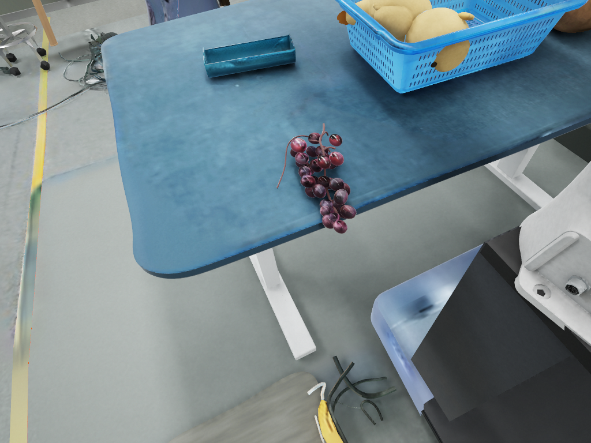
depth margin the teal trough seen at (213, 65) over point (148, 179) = 4.5 inches
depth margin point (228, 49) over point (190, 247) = 9.2 inches
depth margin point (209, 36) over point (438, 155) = 10.9 inches
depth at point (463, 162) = 20.0 inches
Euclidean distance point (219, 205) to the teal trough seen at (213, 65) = 12.3 inches
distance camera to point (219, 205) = 19.5 inches
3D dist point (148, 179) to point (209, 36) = 17.2 inches
